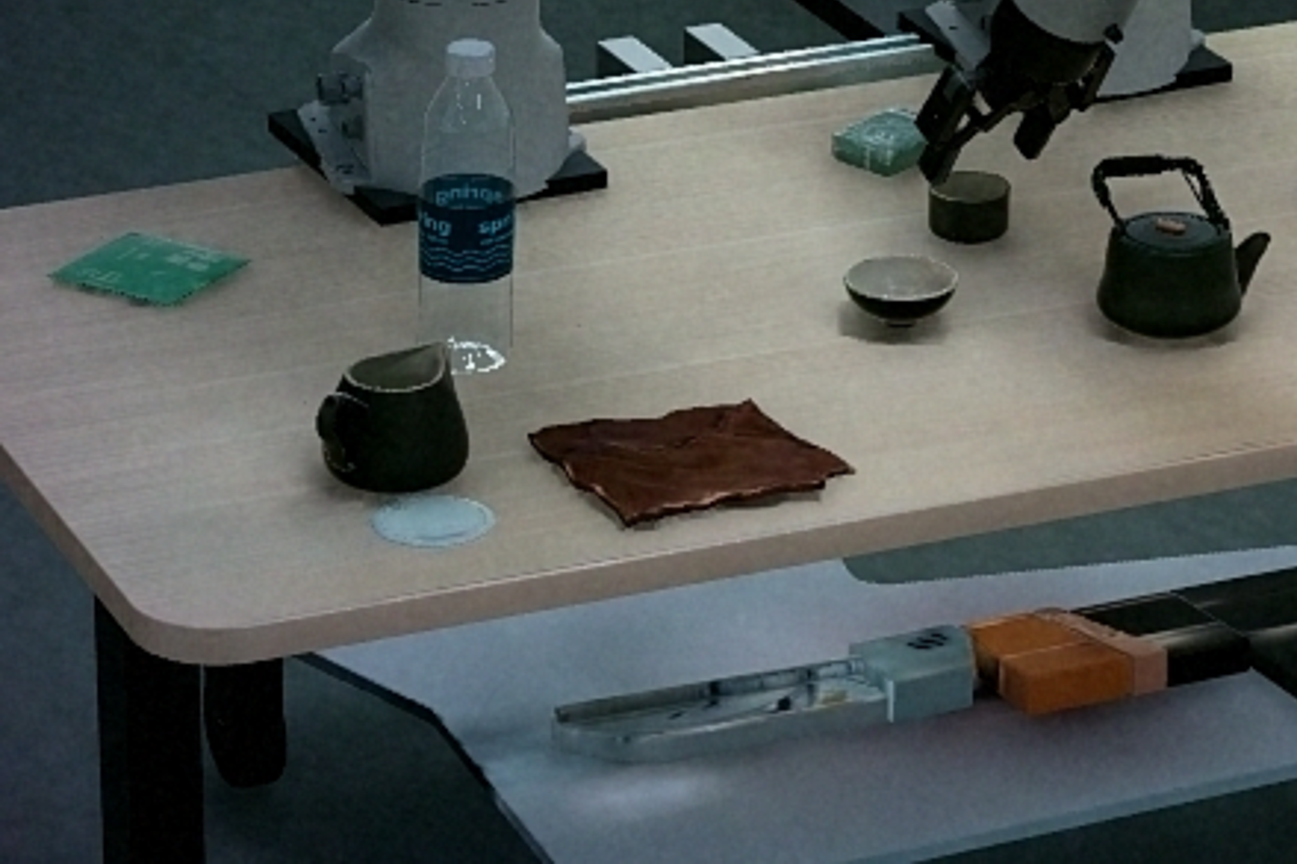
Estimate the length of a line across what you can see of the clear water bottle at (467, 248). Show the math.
Real size: about 19.7 cm
Endpoints: (467, 79), (467, 373)
Apparent size = 373 - 79 = 294 px
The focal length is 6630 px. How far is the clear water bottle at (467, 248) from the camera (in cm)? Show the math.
Depth = focal length * real size / apparent size = 6630 * 19.7 / 294 = 444.3 cm
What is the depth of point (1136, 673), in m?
5.058
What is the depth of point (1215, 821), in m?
5.277
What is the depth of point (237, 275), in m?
4.443
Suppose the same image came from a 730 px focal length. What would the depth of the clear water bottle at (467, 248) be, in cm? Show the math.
Depth = focal length * real size / apparent size = 730 * 19.7 / 294 = 48.9 cm
